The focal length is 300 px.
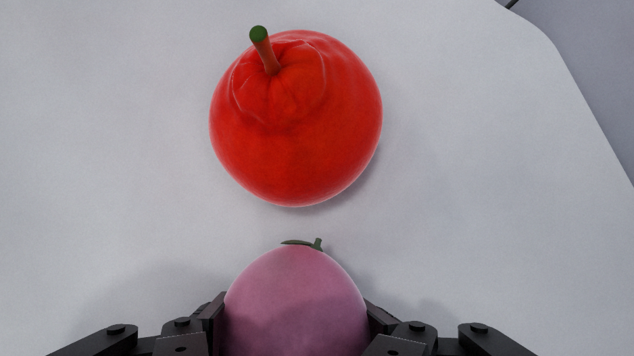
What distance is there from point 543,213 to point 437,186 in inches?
2.55

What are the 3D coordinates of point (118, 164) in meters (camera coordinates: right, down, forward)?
(-0.118, -0.008, 0.174)

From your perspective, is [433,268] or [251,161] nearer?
[251,161]

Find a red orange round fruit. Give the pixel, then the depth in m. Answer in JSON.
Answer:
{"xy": [267, 116], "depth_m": 0.105}

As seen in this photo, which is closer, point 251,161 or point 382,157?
point 251,161

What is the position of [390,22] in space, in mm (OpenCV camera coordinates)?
(45, -97, 190)

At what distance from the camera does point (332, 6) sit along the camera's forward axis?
0.189 metres

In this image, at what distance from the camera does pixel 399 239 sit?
0.587 feet

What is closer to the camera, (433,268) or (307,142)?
(307,142)

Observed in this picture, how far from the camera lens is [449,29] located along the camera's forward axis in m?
0.191

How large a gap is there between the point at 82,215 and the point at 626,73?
311mm

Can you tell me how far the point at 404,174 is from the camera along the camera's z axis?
0.598 feet

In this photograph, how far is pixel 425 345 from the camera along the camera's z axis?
0.075 meters

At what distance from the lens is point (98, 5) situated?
0.595 ft

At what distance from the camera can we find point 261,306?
10.7cm

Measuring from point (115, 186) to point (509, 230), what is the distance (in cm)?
23.3

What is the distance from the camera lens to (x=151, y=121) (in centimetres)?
17.7

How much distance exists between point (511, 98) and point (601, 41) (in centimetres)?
4.9
